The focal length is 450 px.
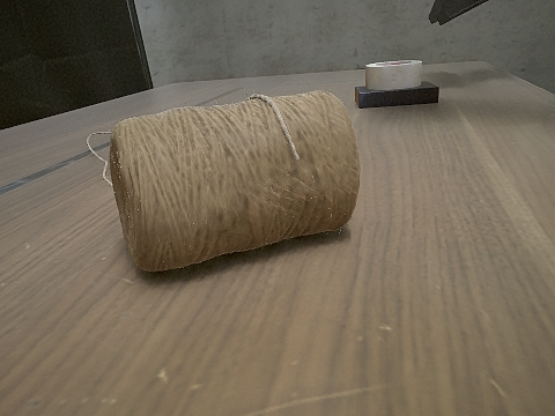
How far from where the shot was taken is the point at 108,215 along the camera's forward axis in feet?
0.883

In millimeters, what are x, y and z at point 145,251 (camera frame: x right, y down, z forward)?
(-53, 17, 175)

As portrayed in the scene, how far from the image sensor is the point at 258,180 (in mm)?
179

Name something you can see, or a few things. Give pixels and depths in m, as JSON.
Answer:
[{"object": "dark rectangular block", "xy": [363, 101], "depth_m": 0.549}, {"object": "white tape roll", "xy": [398, 74], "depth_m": 0.539}]

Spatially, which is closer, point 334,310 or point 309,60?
point 334,310

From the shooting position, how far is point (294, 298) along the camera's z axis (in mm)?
171

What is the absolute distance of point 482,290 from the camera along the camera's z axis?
169mm

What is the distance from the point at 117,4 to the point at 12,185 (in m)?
0.793

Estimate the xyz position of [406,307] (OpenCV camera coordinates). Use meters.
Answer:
(0.045, 0.035, 0.161)

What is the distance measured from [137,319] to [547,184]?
0.237 meters

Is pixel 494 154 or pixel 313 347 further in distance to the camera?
pixel 494 154

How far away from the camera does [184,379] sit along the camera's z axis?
13.3 cm

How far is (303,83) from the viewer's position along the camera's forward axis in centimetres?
87.2

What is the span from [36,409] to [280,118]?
0.441 ft

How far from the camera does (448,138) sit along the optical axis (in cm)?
38.4

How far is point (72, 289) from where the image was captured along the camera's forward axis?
0.187m

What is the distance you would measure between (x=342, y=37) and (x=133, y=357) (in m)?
1.016

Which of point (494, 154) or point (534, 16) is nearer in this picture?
point (494, 154)
